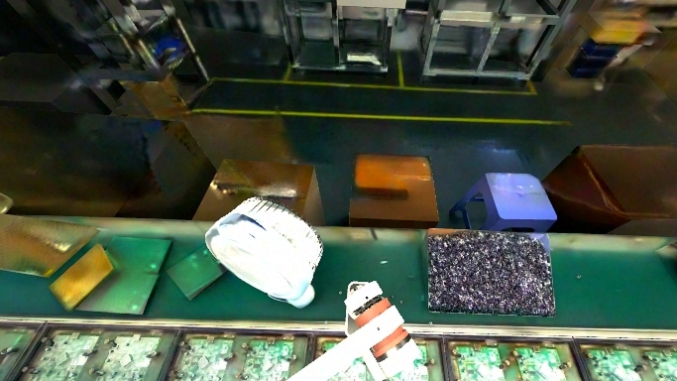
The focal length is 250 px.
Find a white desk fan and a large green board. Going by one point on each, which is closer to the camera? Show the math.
White desk fan: at (265, 247), depth ≈ 46.1 cm
Large green board: at (134, 260), depth ≈ 67.4 cm
Comparison: 46.1 < 67.4
Answer: white desk fan
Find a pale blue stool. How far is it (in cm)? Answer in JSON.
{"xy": [525, 190], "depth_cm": 124.4}
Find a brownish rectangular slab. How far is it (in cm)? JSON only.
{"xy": [43, 240], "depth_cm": 68.1}
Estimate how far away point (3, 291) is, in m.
0.640
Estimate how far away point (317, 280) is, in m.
0.679
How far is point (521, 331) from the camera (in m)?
0.622
